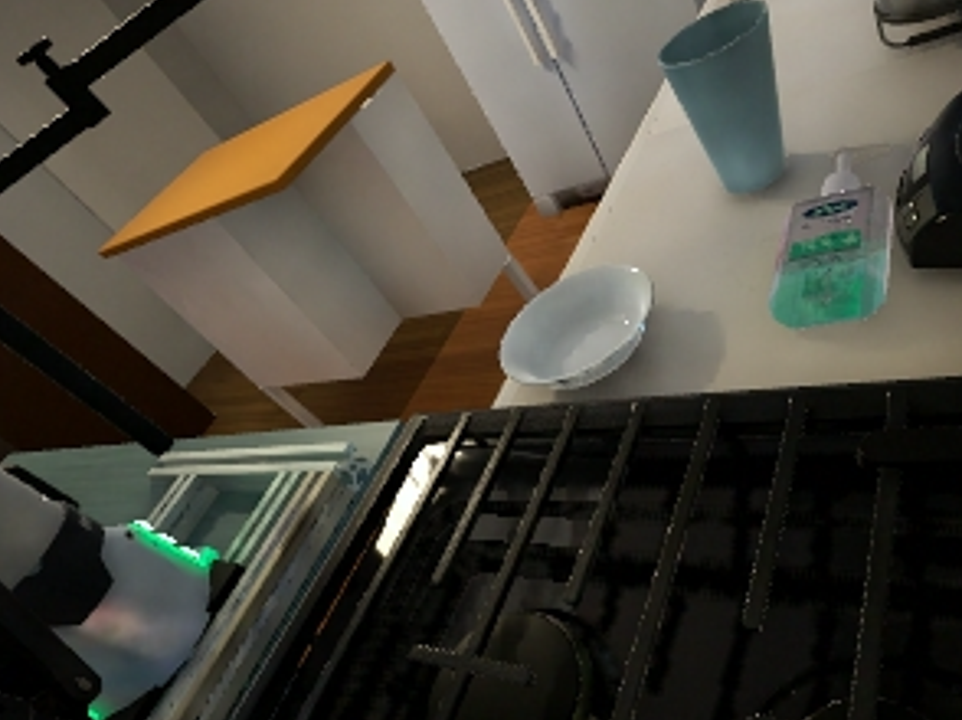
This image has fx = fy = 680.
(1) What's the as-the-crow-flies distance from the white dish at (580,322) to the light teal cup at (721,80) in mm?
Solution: 214
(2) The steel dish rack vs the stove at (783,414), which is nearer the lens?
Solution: stove
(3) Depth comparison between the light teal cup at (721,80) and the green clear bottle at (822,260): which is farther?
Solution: light teal cup
